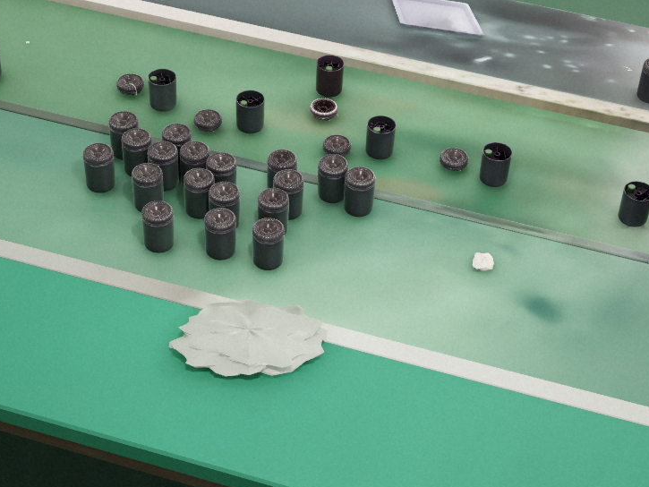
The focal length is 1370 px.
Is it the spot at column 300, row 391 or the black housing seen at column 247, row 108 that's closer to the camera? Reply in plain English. Comparing how far the spot at column 300, row 391 and the black housing seen at column 247, row 108 are from the camera, the nearer is the spot at column 300, row 391.
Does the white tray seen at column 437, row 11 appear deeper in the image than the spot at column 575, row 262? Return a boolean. true
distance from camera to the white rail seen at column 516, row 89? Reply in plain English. The depth of the white rail seen at column 516, row 89 is 3.07 meters.
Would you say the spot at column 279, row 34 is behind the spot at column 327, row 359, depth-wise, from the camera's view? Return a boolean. true
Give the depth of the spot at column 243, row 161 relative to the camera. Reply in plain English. The distance between the lens and the spot at column 243, row 161 is 2.89 meters.
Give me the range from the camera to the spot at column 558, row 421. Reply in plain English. By my estimate, the spot at column 558, row 421 is 2.38 meters from the camera.
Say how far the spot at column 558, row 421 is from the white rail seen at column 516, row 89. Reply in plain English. Measured point to point, the spot at column 558, row 421 and the white rail seen at column 516, row 89 are 0.96 meters apart.
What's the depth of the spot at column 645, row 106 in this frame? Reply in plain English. The camera's distance to the spot at column 645, row 106 comes out to 3.05 meters.
